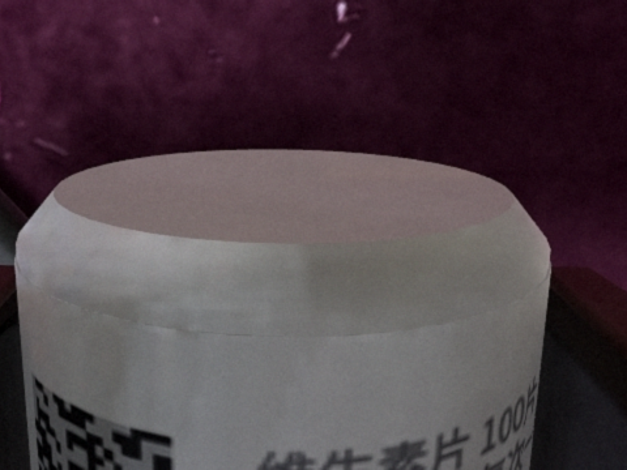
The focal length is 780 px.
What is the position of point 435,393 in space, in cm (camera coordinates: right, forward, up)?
(0.6, 4.1, -0.8)

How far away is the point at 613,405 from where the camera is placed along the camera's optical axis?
0.042m

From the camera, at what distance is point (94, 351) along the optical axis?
0.041m

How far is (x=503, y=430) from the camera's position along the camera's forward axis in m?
0.046

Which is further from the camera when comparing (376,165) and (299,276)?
(376,165)

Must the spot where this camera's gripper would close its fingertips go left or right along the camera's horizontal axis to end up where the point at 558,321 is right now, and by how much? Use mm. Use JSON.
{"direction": "right", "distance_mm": 19}

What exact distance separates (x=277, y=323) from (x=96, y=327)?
10 mm

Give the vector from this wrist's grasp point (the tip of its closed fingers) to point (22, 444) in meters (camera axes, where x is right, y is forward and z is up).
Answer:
(-0.017, -0.014, 0.002)

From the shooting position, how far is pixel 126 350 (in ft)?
0.131

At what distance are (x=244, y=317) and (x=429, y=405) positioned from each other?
0.011m

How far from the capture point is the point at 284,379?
0.039 m

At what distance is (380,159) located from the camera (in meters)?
0.065

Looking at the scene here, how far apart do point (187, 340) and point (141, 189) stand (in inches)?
0.63

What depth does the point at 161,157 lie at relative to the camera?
0.064 meters

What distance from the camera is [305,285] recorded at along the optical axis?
0.039 metres

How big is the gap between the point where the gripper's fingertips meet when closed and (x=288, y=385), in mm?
28

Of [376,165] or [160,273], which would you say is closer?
[160,273]

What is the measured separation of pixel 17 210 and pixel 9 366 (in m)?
0.090

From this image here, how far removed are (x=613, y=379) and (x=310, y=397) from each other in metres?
0.018

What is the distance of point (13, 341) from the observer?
49 millimetres

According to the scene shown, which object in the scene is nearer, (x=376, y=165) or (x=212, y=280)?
(x=212, y=280)

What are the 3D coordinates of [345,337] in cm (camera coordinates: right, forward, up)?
(0.2, 3.8, -0.5)

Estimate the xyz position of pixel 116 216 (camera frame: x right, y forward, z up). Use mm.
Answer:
(-11, 44, 1)
